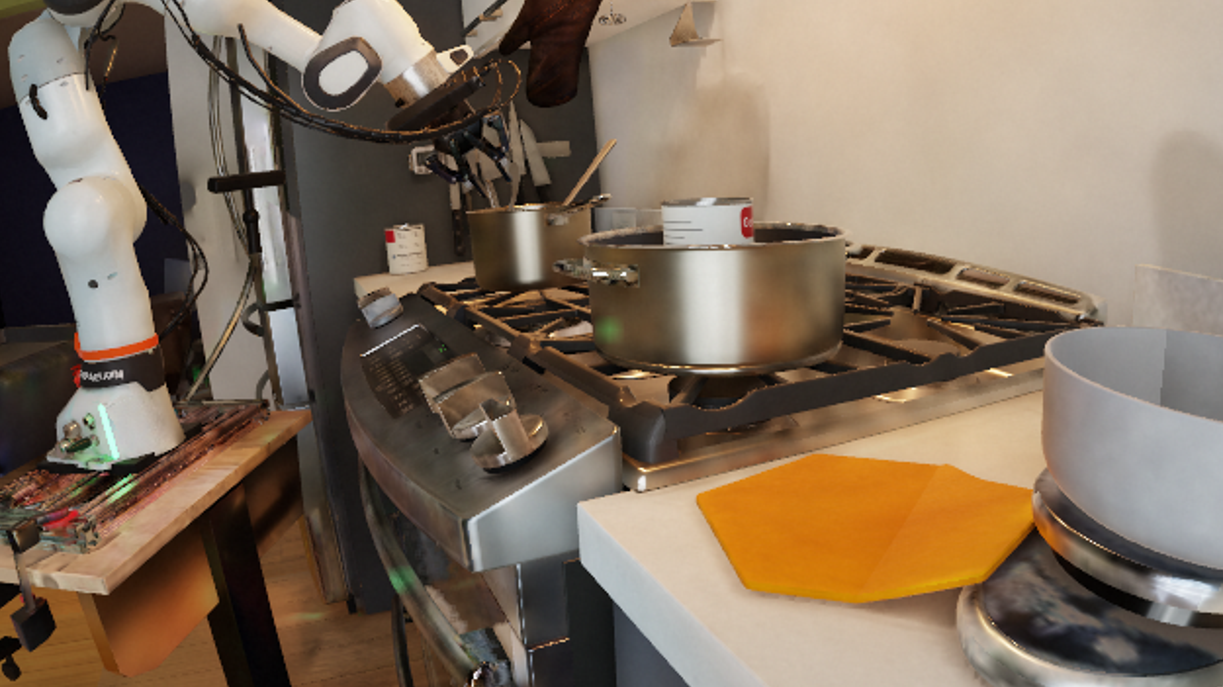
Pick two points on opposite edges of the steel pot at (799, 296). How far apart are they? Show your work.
Physical span ≈ 19.4 cm
Edges: (589, 305), (845, 295)
Span in pixels = √((845 - 589)² + (305 - 295)²) = 256 px
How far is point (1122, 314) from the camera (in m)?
0.629
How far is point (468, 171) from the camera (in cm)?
108.2
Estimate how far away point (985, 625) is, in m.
0.250
